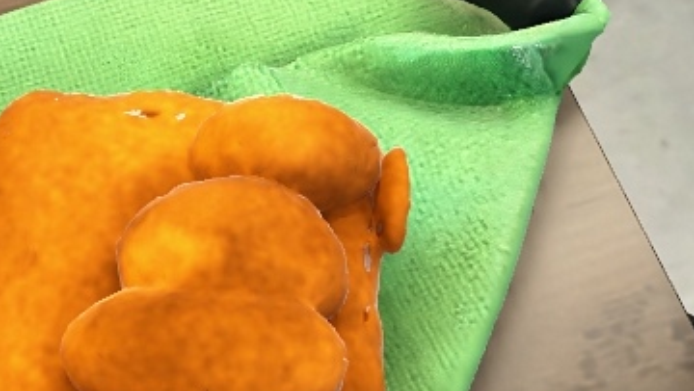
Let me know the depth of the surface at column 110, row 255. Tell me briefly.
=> Looks like 41.8 centimetres.
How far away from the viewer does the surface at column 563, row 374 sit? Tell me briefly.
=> Somewhere near 47.5 centimetres.
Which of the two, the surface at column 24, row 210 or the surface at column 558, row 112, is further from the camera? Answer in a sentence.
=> The surface at column 558, row 112 is more distant.
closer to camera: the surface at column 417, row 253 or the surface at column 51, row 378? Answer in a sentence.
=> That's the surface at column 51, row 378.
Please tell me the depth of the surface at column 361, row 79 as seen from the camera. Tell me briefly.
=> Approximately 49.1 centimetres.
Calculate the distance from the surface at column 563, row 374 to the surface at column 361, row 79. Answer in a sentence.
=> It's about 9.0 centimetres.
